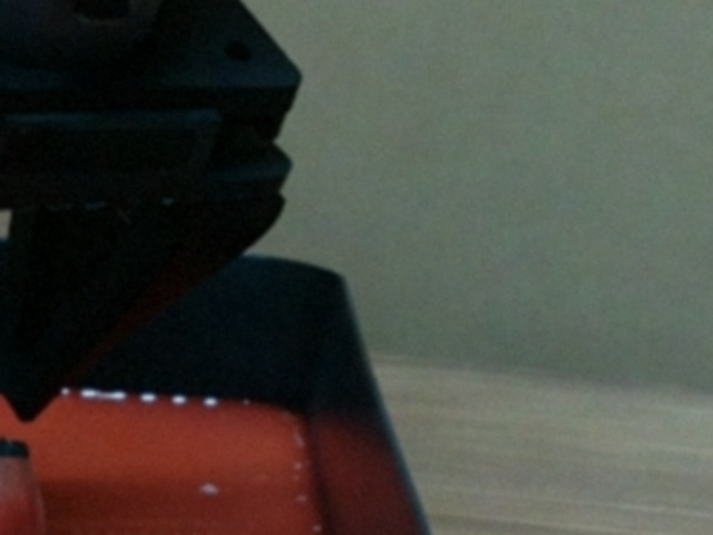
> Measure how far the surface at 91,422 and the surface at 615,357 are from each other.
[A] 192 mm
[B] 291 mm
A
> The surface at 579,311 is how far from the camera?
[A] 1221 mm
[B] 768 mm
B
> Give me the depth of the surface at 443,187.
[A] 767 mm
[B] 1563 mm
A
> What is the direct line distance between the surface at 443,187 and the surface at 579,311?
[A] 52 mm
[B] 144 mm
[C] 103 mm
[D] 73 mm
A
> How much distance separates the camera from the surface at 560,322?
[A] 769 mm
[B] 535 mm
A
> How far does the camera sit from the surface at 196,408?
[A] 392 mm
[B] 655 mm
B
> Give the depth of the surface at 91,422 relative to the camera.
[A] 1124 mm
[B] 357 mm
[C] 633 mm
C
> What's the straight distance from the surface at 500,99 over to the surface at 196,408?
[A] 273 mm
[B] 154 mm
B
